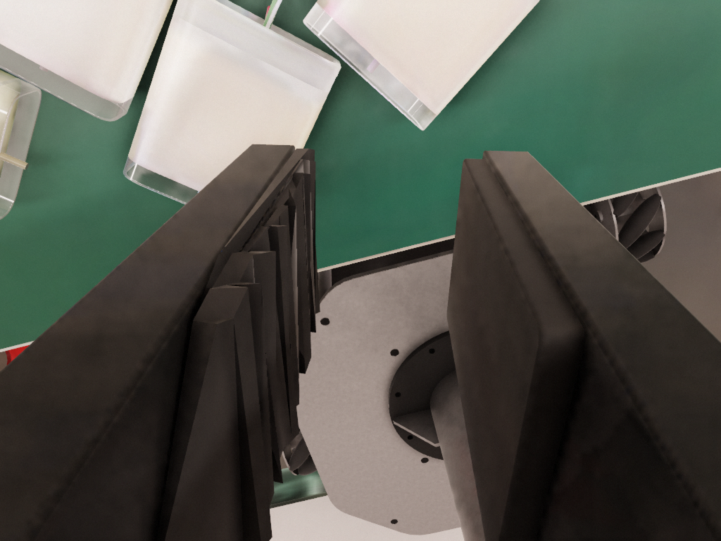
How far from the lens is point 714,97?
6.18 inches

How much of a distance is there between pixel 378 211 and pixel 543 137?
0.055 m

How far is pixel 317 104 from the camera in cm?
13.5

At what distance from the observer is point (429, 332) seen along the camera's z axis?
720 millimetres

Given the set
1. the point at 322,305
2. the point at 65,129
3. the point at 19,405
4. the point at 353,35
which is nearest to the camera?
the point at 19,405

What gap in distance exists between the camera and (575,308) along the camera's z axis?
0.125 feet

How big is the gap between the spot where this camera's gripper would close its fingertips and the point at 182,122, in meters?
0.078

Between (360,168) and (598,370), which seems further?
(360,168)

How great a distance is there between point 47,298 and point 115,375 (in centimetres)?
17.0

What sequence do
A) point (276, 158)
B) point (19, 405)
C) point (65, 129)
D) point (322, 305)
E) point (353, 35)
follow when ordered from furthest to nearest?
point (322, 305) > point (65, 129) > point (353, 35) > point (276, 158) > point (19, 405)

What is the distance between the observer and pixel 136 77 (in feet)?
0.445

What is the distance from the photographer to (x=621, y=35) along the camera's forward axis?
147 mm

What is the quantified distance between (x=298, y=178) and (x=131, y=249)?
12.2 cm

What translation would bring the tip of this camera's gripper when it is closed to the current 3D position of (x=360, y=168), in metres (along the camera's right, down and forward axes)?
(-0.004, -0.026, 0.078)

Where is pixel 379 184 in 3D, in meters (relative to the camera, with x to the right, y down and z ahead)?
(0.006, -0.027, 0.163)

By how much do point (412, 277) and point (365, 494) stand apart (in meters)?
0.406

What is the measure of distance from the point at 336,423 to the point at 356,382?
8.1 cm

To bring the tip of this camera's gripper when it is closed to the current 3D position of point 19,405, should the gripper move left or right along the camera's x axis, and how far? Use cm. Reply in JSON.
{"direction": "left", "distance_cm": 2.2}

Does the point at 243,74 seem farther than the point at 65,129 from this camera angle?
No

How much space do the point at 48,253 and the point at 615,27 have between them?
182 mm

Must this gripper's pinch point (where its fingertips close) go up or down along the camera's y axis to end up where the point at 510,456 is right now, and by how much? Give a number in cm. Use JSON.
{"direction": "down", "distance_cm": 2.0}

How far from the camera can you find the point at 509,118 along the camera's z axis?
0.156 m

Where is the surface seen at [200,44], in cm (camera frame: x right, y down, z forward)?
(-3.8, -5.4, 12.6)

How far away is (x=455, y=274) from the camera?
0.258ft

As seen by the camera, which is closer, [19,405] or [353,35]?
[19,405]

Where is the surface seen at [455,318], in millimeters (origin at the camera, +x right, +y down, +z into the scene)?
(14, 7, 78)

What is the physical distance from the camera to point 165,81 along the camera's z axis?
0.425 feet
